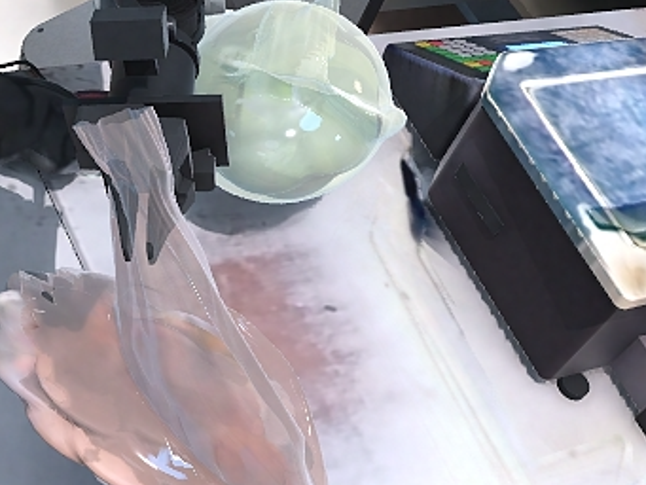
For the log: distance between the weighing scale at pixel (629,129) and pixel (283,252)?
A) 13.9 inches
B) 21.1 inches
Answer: A) 13.9 inches
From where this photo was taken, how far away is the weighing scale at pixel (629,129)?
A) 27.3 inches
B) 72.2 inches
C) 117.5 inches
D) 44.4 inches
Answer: D) 44.4 inches
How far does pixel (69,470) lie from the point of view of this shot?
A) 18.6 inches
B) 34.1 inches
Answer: B) 34.1 inches
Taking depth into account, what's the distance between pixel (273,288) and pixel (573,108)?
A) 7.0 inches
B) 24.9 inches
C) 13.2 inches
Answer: C) 13.2 inches
